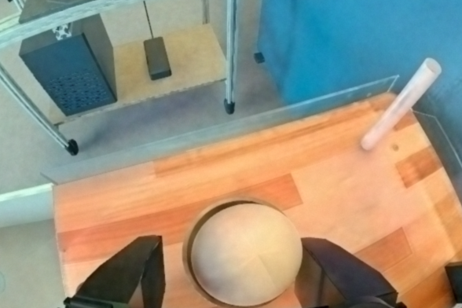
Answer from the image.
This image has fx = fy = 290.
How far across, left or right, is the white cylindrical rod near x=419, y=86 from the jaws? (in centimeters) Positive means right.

13.9

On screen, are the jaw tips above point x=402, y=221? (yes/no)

No

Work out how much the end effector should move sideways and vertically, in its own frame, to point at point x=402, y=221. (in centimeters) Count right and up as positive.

16.8, -3.6

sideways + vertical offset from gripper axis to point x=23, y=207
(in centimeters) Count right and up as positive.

-22.7, -4.1

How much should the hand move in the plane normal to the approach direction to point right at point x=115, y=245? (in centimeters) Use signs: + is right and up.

-9.3, -4.7

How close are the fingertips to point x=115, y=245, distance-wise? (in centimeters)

15.3

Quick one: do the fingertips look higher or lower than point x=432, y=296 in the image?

Higher

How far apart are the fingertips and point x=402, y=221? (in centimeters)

20.6

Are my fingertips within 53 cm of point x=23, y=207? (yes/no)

Yes

